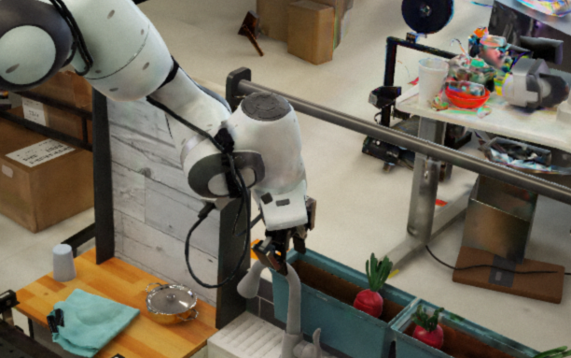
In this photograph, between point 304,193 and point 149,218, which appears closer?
point 304,193

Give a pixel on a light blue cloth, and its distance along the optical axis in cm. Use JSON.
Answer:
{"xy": [105, 321], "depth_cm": 174.3}

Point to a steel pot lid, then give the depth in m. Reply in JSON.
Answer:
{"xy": [181, 299], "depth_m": 1.770}

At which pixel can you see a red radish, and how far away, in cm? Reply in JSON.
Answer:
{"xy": [369, 296], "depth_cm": 157.9}

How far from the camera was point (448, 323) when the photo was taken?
1.548 meters

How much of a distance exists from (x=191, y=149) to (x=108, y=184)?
0.620 m

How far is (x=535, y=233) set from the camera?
3173 mm

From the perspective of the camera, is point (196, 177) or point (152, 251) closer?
point (196, 177)

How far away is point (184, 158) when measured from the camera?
4.269 ft

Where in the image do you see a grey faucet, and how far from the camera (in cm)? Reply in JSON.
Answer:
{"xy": [293, 305], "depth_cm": 159.4}

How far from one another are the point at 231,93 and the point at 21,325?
55.41 inches

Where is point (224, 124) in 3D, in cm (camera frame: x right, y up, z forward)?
(-8.7, 7.7, 128.5)

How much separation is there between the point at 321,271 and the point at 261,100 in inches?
19.69

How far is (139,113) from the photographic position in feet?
5.685

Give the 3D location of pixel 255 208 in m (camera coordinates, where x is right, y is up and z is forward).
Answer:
(-0.109, -0.107, 3.246)

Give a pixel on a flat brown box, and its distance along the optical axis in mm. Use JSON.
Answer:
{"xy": [496, 278], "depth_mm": 2881}

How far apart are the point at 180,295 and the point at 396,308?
439 millimetres

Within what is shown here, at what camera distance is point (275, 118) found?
1.264 meters

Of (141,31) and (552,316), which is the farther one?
(552,316)

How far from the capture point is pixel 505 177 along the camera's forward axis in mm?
1283

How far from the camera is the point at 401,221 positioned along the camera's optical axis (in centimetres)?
321.1

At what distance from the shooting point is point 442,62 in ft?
8.610
